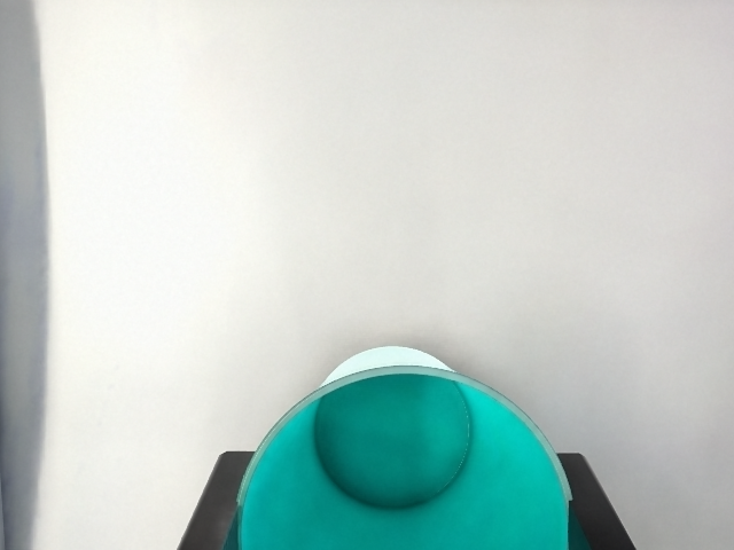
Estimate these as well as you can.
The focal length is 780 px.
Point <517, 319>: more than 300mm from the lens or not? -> No.
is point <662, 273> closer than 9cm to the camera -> No.
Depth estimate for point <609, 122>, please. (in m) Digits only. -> 0.190
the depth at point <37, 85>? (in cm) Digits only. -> 19.7
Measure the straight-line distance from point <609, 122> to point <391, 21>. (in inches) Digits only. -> 2.3
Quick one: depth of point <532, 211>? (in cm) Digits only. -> 19.2
